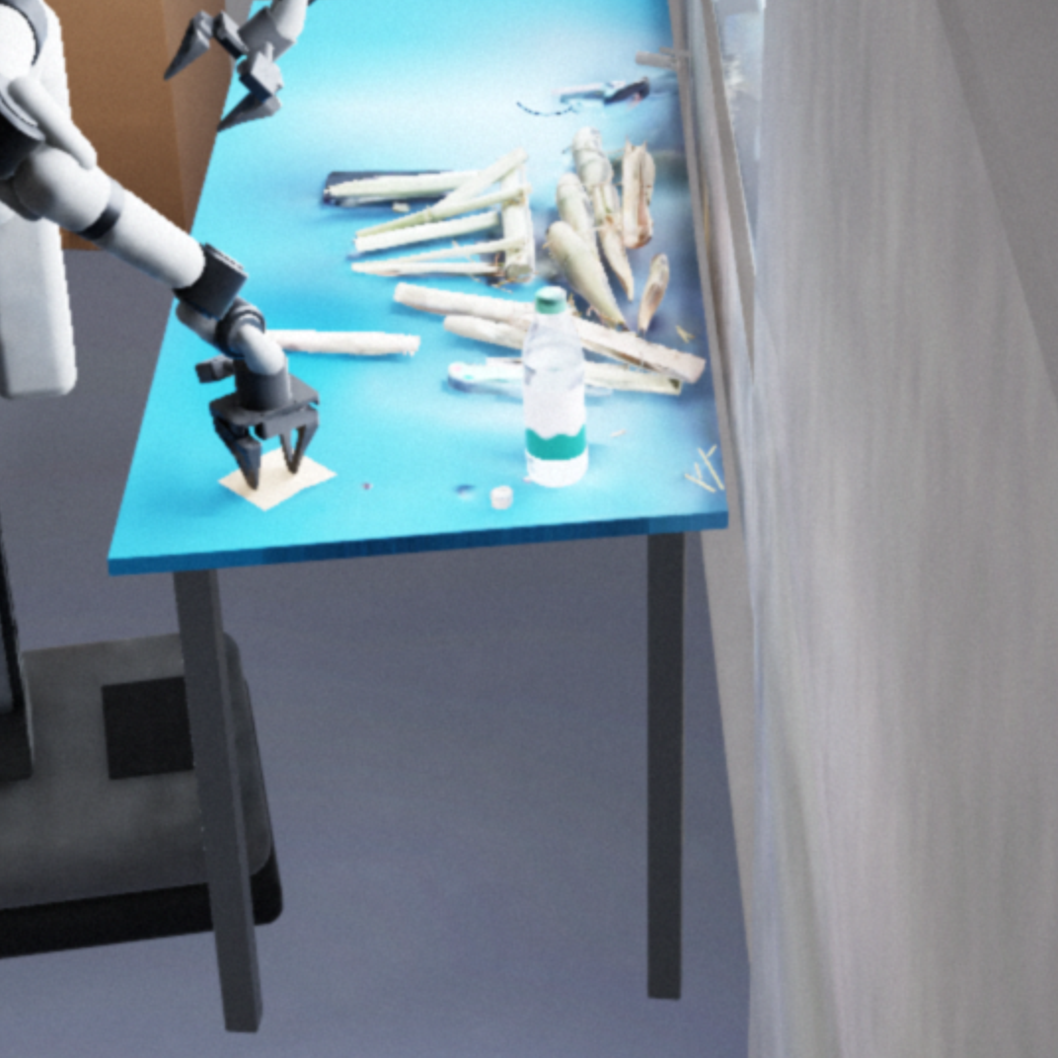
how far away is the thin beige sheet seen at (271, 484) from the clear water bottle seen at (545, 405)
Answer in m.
0.31 m

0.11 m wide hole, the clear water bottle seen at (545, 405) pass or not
yes

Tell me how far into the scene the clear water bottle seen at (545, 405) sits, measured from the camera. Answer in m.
2.92 m

